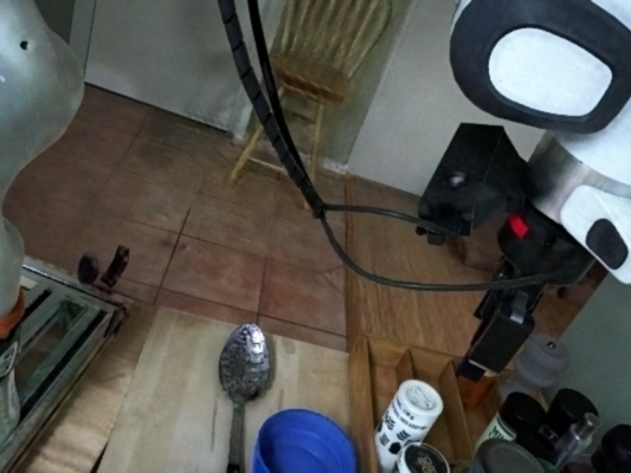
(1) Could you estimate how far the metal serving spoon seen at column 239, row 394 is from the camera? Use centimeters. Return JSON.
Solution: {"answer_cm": 73.5}
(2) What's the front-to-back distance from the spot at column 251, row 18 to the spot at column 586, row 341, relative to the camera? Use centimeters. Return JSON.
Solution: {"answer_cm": 41.0}
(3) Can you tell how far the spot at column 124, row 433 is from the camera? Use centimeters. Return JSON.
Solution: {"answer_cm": 64.6}
